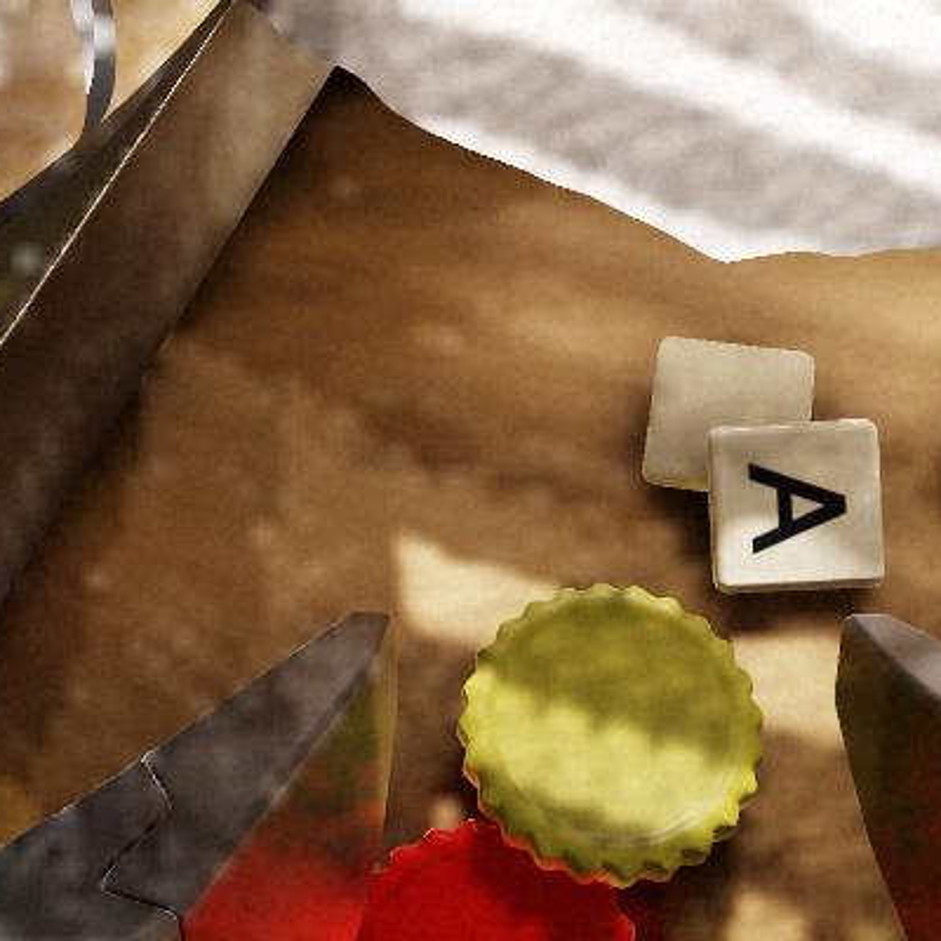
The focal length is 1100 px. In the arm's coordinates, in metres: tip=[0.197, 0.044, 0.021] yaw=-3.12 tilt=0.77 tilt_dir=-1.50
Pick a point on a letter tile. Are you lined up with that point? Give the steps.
Letter tile: pixel (815, 495)
Where the gripper would land if it went straight down: (614, 679)
Gap right in the picture ≈ 0.022 m
Gap up in the picture ≈ 0.020 m
Picture right, in the arm's axes = (cos(yaw), sin(yaw)) = (cos(-3.12), sin(-3.12)) = (-1.000, -0.022)
Picture up, in the arm's axes = (-sin(yaw), cos(yaw)) = (0.022, -1.000)
Move = gap right × picture right + gap up × picture up = 0.022 × (-1.000, -0.022) + 0.020 × (0.022, -1.000) = (-0.022, -0.020) m
Goal = tip + move = (0.197, 0.044) + (-0.022, -0.020) = (0.175, 0.024) m
Length of the move = √((-0.022)² + (-0.020)²) = 0.030 m
Lined up (within 0.02 m)? 0.030 ≥ 0.02, so no
